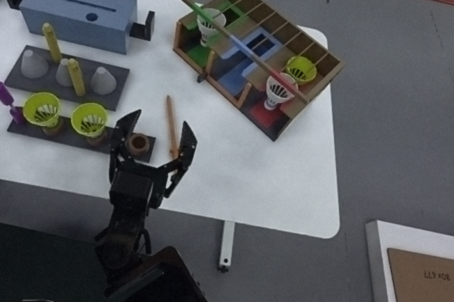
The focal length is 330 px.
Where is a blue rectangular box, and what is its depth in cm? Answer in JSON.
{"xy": [105, 14], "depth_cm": 78.3}
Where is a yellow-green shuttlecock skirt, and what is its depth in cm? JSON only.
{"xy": [77, 120], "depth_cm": 65.3}
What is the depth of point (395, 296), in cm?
130.9
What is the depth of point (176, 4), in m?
0.96
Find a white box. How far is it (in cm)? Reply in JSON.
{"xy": [418, 243], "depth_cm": 143.6}
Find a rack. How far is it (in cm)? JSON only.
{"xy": [240, 65], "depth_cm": 87.8}
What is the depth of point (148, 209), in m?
0.49
